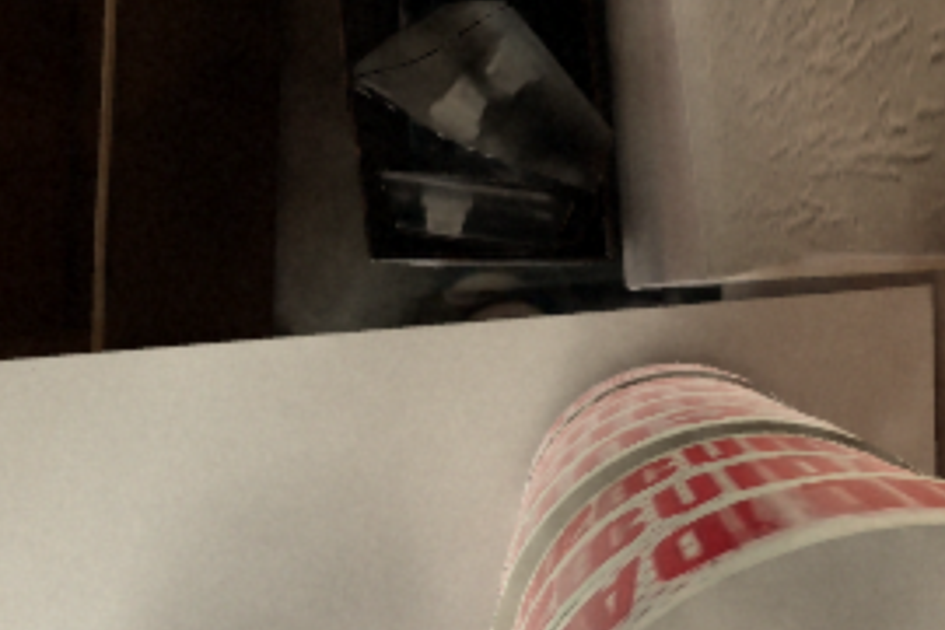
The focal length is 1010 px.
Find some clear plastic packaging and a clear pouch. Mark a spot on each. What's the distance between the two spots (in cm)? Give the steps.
Clear plastic packaging: pixel (435, 201), depth ≈ 90.6 cm
Clear pouch: pixel (488, 89), depth ≈ 88.1 cm
Offset across the image ≈ 10.4 cm
Depth offset = 90.6 − 88.1 = 2.5 cm
Straight-line distance = √(offset across the image² + depth offset²) = √(10.4² + 2.5²) = 10.7 cm
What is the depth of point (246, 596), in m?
0.498
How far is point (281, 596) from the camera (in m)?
0.498
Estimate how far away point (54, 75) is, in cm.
111.8
